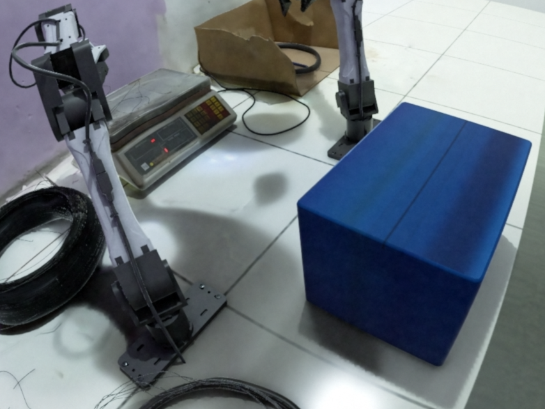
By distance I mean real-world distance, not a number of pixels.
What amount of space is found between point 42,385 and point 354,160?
0.608 meters

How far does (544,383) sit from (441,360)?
168 mm

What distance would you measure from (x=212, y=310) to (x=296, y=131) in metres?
0.542

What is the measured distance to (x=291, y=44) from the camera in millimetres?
1401

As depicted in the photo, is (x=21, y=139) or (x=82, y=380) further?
(x=21, y=139)

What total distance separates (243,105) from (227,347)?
29.51 inches

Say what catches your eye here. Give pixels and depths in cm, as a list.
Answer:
- black power cord [271,134]: 99.6 cm
- digital scale [203,119]: 97.3 cm
- thin wire ring [213,380]: 50.3 cm

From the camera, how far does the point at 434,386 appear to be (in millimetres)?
486

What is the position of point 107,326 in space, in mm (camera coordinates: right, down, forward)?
(-282, 208, 621)

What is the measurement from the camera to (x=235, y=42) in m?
1.112

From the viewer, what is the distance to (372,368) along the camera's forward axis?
525 mm

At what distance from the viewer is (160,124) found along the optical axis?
3.003 ft

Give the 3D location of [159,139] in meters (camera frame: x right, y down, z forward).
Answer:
(-0.265, -0.146, 0.899)

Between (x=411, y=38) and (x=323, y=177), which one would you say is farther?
(x=411, y=38)

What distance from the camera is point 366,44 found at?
1.444 m

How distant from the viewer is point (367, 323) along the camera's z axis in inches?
21.58

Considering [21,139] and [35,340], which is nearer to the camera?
[35,340]

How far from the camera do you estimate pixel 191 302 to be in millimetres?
634
